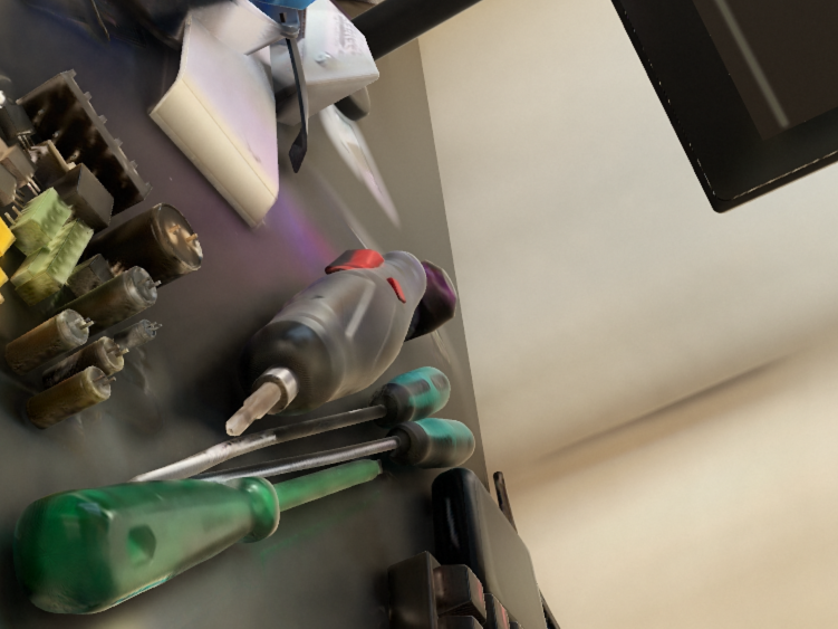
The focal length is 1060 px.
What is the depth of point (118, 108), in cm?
38.7
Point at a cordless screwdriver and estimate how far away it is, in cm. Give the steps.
Position in the image: (374, 315)
Edges: (282, 306), (364, 388)
Size in pixels = √((364 − 282)² + (388 − 306)²) = 116 px
Actual size ≈ 4.4 cm
Distance from the camera = focal length × actual size / size in pixels = 1060 × 4.4 / 116 = 40.2 cm
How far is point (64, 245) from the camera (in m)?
0.285
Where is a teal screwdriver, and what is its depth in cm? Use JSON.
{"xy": [425, 451], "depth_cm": 46.3}
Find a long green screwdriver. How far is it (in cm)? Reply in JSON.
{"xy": [132, 530], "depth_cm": 23.1}
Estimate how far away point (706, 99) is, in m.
0.359
